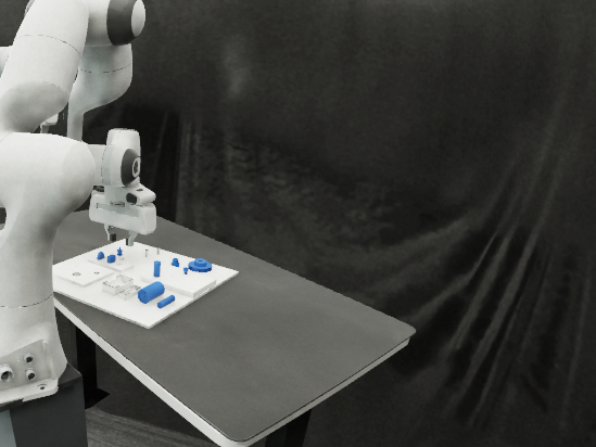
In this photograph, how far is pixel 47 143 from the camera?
22.19 inches

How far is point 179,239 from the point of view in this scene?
1.444m

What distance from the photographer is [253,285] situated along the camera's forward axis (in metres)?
1.181

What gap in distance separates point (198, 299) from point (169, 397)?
36.2cm

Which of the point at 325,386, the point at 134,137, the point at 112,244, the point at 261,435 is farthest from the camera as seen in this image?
the point at 112,244

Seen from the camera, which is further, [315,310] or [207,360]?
[315,310]

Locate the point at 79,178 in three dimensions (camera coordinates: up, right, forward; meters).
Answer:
(0.064, -0.277, 0.577)

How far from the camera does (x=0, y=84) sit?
57.8 cm

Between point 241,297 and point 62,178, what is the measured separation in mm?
616

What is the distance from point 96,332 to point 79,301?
5.58 inches

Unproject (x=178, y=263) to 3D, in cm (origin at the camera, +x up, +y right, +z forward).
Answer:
(-10.0, -30.5, 120.7)

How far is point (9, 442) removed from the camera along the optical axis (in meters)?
0.639

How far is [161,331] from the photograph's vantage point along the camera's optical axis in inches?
35.08

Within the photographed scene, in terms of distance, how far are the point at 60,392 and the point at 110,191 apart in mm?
567

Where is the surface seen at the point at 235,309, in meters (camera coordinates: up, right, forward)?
(-0.188, -0.137, 1.037)

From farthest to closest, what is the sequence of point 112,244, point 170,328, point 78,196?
1. point 112,244
2. point 170,328
3. point 78,196

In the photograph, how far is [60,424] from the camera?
0.687 metres

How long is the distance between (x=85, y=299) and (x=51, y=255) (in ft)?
1.105

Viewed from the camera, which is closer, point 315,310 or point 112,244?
point 315,310

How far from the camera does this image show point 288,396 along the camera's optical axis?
75.6 cm

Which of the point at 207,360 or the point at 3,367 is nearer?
the point at 3,367

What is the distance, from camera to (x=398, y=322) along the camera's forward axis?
1.106m

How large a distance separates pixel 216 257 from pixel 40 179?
806mm
